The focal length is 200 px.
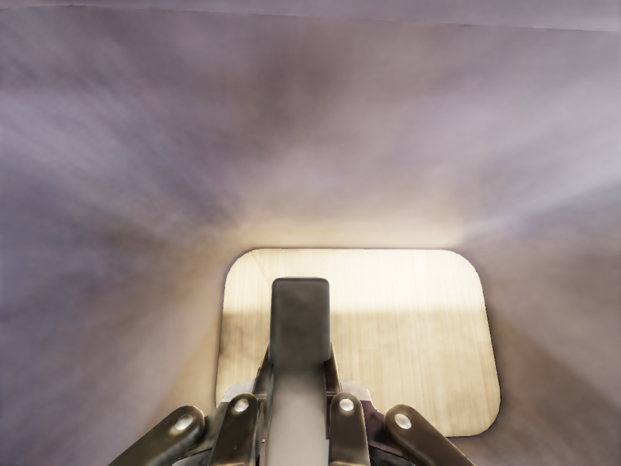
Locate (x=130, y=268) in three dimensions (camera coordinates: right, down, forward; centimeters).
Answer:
(-10.1, 2.0, 11.2)

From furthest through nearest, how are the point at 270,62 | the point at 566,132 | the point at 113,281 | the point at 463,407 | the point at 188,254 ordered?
the point at 463,407, the point at 188,254, the point at 113,281, the point at 566,132, the point at 270,62

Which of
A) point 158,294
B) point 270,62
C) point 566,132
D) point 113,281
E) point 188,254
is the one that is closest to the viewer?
point 270,62

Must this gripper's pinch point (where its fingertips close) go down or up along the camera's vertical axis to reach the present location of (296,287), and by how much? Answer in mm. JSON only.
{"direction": "up", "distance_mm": 44}

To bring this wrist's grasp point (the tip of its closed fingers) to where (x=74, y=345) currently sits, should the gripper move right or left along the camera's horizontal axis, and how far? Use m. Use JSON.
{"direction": "left", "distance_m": 0.097}

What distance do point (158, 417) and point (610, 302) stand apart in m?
0.314

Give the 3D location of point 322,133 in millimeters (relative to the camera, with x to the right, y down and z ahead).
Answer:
(5, -40, 80)

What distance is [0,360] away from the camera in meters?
0.067

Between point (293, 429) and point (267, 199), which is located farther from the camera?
point (267, 199)

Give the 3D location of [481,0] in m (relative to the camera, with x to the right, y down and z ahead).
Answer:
(0.043, -0.058, 0.050)

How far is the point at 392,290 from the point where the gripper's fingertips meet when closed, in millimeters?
137

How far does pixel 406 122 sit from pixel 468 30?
0.090 feet

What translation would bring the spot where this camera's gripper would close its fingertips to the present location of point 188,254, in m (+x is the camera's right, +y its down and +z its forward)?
(-0.088, -0.056, 0.034)

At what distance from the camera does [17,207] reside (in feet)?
0.227

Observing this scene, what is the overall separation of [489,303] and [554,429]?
99mm

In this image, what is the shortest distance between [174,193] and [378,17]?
116 millimetres

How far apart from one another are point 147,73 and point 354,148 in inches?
2.94

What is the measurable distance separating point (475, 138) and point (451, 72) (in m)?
0.036

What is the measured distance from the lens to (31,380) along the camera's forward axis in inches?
2.91

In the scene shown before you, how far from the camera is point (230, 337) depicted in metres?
0.202

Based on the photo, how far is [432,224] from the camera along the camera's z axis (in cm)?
16.7

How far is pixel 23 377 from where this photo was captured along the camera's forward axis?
0.237 ft

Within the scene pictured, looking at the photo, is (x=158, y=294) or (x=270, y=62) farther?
(x=158, y=294)

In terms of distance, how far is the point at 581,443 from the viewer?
148mm

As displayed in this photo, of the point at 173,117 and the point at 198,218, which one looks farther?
the point at 198,218

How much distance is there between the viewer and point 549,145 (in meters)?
0.087

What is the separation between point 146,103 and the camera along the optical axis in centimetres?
6.8
